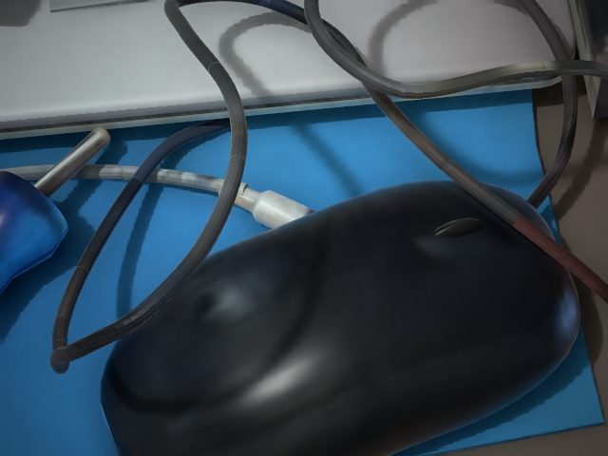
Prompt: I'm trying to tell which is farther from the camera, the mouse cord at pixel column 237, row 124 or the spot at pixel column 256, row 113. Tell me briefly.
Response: It would be the spot at pixel column 256, row 113.

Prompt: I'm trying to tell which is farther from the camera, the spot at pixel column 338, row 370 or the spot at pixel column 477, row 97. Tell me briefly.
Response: It would be the spot at pixel column 477, row 97.

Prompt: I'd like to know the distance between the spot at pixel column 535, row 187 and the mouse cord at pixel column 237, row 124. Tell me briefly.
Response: Just about 11.5 cm.

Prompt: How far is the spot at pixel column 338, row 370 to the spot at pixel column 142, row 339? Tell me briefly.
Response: About 5.3 cm, straight-line.

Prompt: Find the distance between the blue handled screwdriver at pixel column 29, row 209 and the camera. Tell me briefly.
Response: I'd estimate 50.6 cm.

